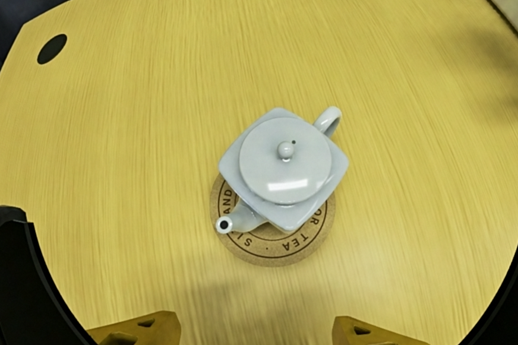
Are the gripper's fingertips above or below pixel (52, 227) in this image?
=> Below.
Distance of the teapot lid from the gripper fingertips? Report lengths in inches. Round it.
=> 3 inches.
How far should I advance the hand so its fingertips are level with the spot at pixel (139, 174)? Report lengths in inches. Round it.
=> 6 inches.
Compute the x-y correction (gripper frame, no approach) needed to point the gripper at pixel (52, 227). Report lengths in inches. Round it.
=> Left: 8 inches, down: 2 inches.
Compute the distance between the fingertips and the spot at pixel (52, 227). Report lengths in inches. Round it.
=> 9 inches.
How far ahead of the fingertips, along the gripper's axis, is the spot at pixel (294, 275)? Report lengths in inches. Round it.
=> 3 inches.
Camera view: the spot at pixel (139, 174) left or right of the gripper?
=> Left.
